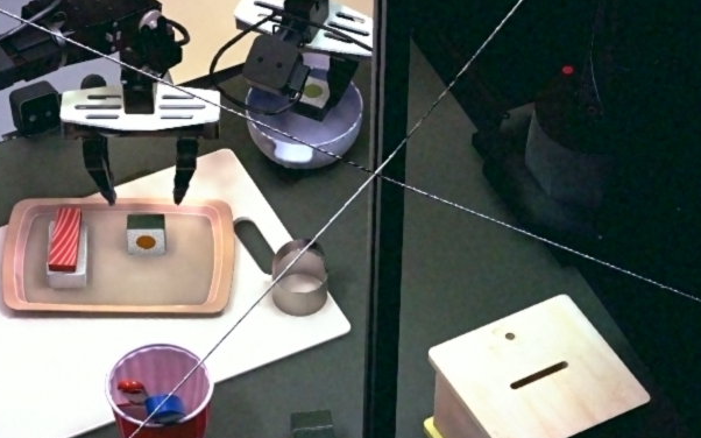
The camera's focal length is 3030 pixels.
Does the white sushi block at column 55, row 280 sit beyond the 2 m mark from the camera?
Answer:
yes
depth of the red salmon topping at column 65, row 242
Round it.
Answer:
2.9 m
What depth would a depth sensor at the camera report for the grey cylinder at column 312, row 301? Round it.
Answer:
2.9 m
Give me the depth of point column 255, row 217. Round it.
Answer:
3.0 m
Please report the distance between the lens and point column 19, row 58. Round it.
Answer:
2.7 m
